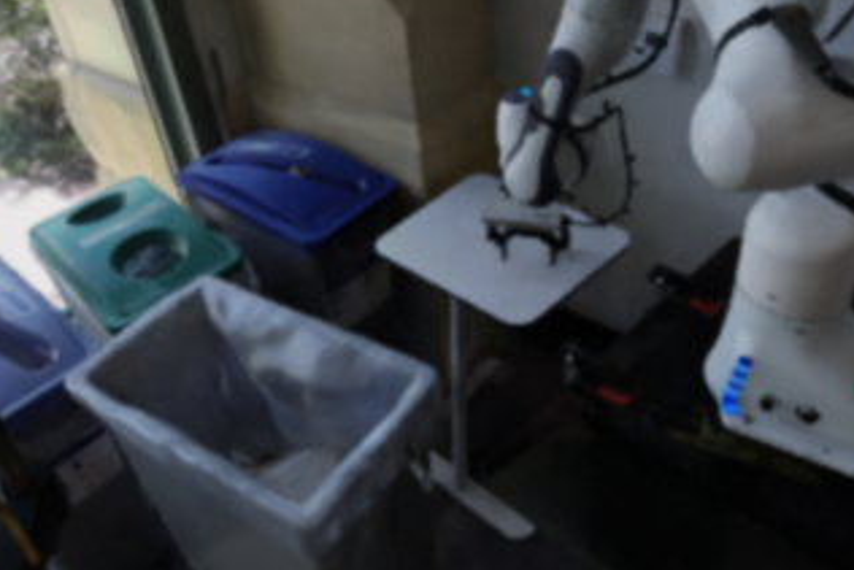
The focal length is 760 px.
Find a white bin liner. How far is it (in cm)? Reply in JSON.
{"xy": [231, 403], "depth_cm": 126.8}
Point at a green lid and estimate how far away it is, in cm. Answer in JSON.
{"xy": [217, 257], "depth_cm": 147.9}
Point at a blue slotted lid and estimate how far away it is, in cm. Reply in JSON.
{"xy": [268, 201], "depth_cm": 164.4}
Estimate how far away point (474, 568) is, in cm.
161.3
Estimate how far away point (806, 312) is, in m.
0.73
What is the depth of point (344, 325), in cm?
177.0
